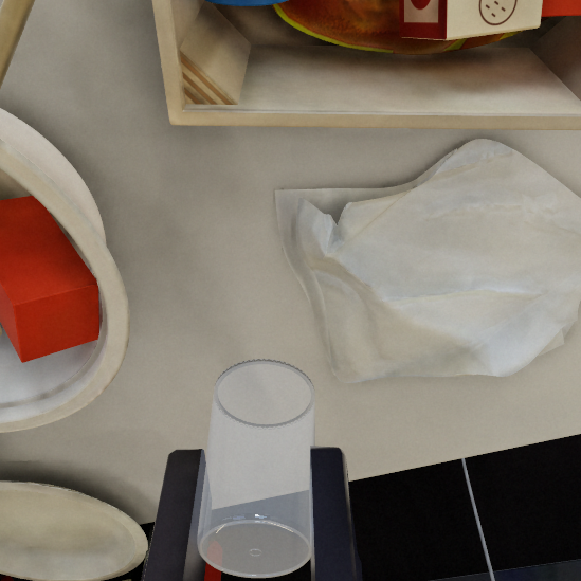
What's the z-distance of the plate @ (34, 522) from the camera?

The plate @ (34, 522) has a depth from the camera of 40.6 cm.

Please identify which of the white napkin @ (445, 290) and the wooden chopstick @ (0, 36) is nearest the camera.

Of the white napkin @ (445, 290) and the wooden chopstick @ (0, 36), the shallower in depth is the wooden chopstick.

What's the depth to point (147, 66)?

From where the picture was taken, point (147, 66) is about 20.0 cm away.

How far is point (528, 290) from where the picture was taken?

The camera sees point (528, 290) at a depth of 25.6 cm.

